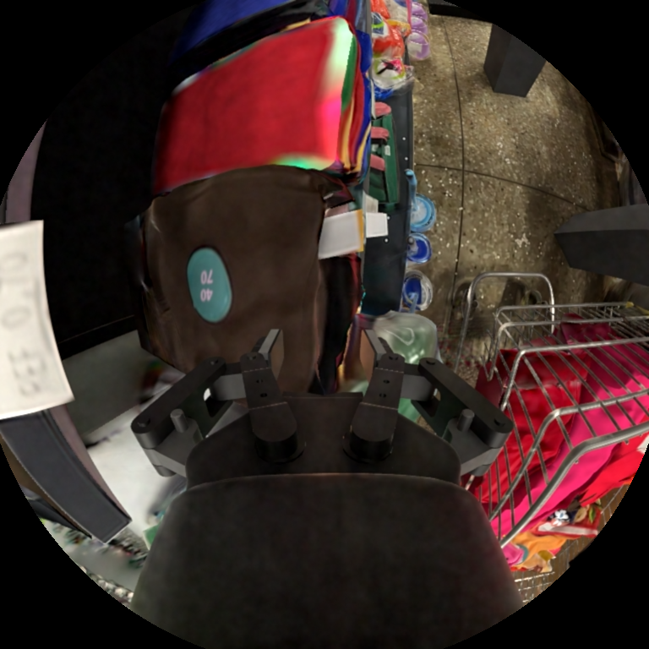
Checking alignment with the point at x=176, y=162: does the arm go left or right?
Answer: Left
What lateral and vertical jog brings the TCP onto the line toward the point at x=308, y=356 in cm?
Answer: 1.0 cm left; 2.2 cm down
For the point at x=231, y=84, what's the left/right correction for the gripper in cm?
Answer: 11.4 cm left
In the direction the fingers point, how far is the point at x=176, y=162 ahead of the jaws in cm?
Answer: 16.1 cm
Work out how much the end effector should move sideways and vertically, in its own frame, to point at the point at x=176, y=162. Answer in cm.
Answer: 20.6 cm left; 20.1 cm up
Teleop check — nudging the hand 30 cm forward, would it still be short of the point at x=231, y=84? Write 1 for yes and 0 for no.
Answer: 0
